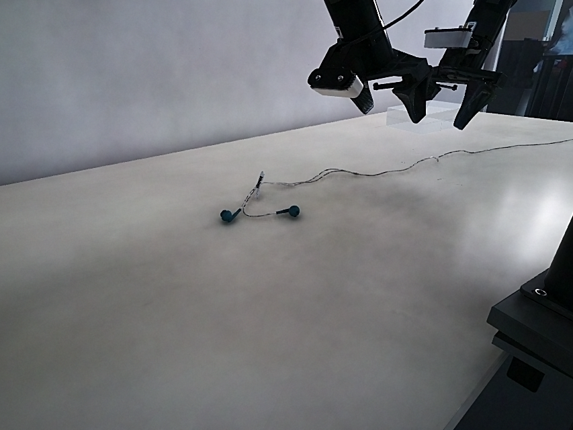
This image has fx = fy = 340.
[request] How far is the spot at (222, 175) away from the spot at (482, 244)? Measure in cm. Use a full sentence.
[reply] The distance of the spot at (222, 175) from the spot at (482, 244) is about 43 cm.
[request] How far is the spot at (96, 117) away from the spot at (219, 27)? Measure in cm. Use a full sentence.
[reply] The distance of the spot at (96, 117) from the spot at (219, 27) is about 33 cm.
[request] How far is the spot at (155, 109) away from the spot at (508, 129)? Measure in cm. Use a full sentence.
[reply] The distance of the spot at (155, 109) from the spot at (508, 129) is about 93 cm.
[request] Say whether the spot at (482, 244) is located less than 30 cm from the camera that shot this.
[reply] nope
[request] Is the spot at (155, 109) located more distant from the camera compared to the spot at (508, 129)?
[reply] nope
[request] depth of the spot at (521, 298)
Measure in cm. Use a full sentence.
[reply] The distance between the lens and the spot at (521, 298) is 27 cm.
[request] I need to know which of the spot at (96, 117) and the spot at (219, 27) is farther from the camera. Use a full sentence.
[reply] Looking at the spot at (96, 117) and the spot at (219, 27), the one further back is the spot at (219, 27).
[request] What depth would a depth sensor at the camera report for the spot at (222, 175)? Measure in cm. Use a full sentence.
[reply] From the lens, the spot at (222, 175) is about 63 cm away.
